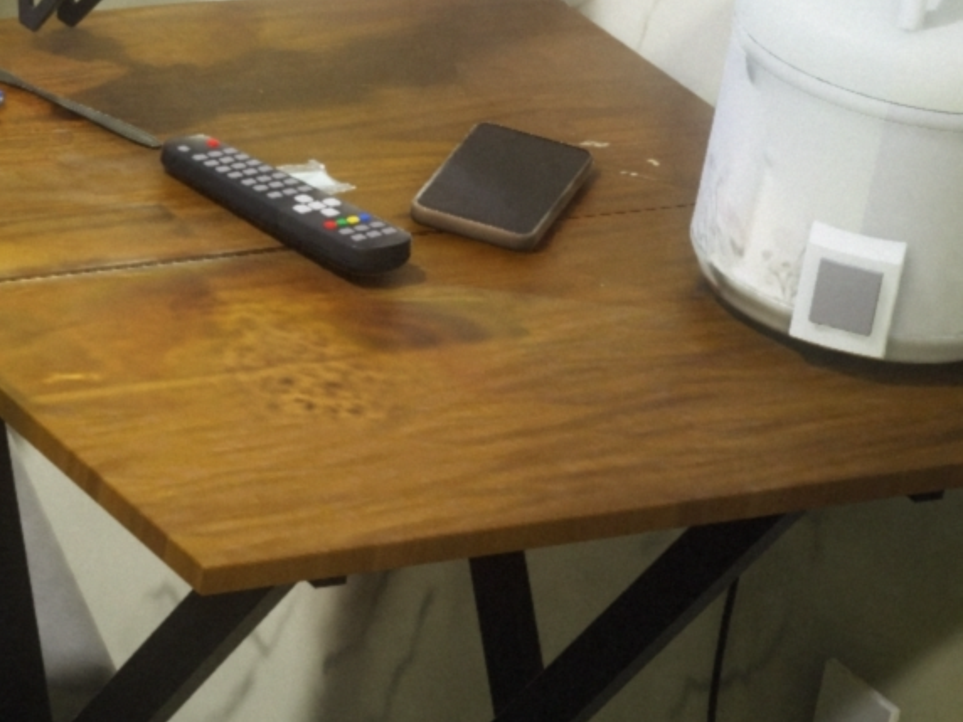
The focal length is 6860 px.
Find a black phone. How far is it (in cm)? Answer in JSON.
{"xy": [492, 196], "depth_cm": 444.5}
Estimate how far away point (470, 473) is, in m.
4.089
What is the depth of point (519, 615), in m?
4.646
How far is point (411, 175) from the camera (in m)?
4.485
